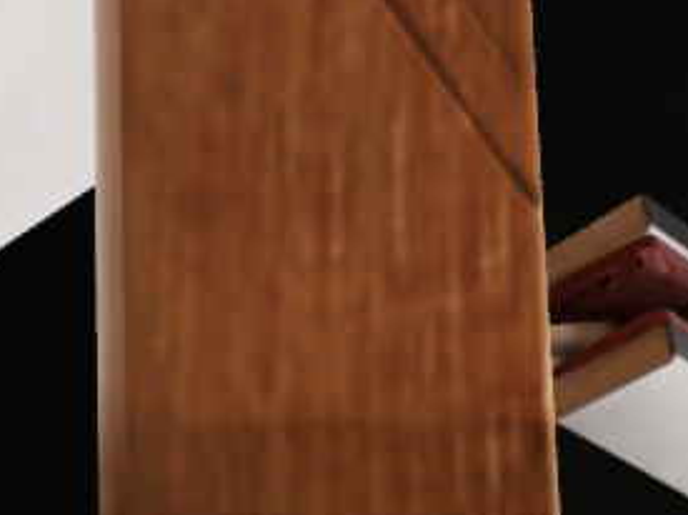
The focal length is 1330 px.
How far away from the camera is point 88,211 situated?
1.33 meters

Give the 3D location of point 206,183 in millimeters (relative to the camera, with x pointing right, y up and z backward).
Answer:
(-6, 3, -61)

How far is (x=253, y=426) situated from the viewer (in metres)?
0.06

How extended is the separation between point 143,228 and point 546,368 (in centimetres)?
1.9

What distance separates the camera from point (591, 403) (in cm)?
14.9

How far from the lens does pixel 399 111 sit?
6.1 centimetres

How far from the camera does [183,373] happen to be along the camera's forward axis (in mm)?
59

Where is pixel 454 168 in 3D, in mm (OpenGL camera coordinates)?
(5, 4, -60)

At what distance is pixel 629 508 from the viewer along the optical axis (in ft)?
4.07

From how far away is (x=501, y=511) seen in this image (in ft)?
0.19

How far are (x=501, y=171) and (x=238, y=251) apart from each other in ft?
0.04

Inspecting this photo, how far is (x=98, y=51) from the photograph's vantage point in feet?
0.21

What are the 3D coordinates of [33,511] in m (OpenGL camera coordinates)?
(-0.331, -0.271, -1.426)

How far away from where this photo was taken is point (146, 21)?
0.06 m
